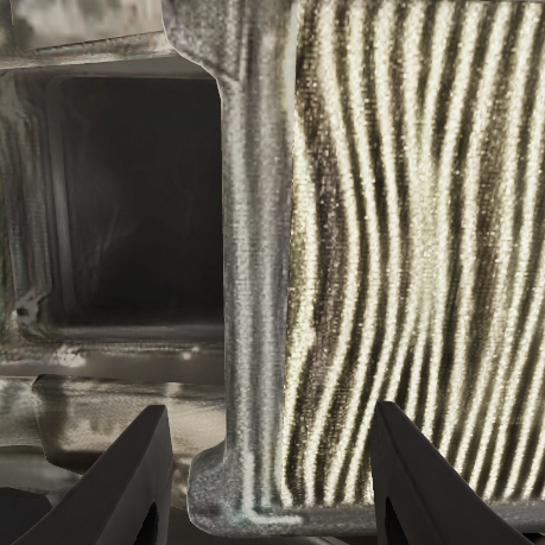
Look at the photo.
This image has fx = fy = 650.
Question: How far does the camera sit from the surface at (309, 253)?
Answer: Roughly 119 mm.

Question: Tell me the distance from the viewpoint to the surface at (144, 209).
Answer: Roughly 317 mm.

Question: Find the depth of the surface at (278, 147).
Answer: Roughly 110 mm.

